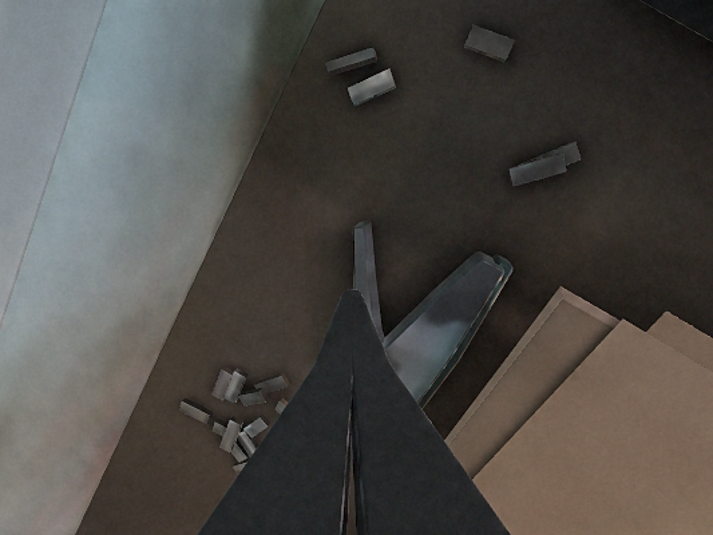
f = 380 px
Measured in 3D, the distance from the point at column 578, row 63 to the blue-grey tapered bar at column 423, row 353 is 166mm.
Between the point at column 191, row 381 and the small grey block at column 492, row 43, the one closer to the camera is the small grey block at column 492, row 43.
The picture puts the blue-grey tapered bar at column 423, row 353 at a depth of 216mm.
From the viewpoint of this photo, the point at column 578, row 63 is 183mm away.
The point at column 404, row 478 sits 52mm from the camera.
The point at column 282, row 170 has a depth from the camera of 225mm.
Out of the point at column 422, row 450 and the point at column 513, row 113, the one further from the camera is the point at column 513, row 113.
